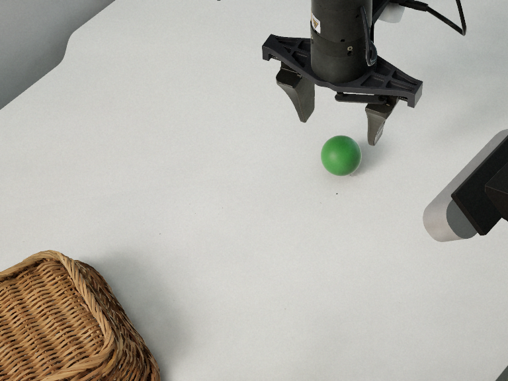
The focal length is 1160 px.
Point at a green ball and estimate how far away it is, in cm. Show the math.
Pixel: (342, 160)
Endpoints: (326, 141), (355, 170)
Apparent size = √((355 − 326)² + (170 − 141)²) = 41 px
Real size ≈ 4.4 cm
Distance from the camera = focal length × real size / apparent size = 1160 × 4.4 / 41 = 124.5 cm
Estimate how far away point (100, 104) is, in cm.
137.0
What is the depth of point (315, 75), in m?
1.130
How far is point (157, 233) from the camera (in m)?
1.227
